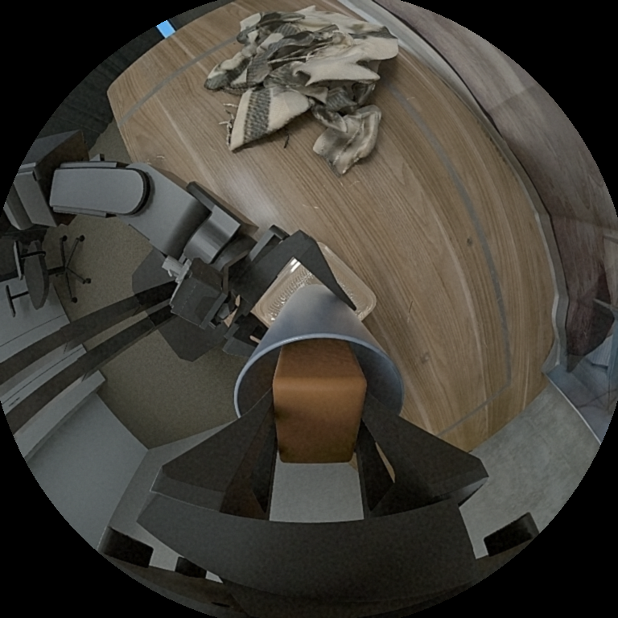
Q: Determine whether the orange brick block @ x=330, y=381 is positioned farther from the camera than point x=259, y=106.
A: no
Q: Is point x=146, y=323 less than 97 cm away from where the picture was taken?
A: yes
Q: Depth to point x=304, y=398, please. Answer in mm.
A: The camera is 81 mm from point x=304, y=398.
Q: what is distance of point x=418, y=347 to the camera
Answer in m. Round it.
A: Maybe 0.37 m.
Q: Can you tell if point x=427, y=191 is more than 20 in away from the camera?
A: no
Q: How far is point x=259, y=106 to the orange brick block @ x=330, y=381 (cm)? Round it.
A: Approximately 37 cm.
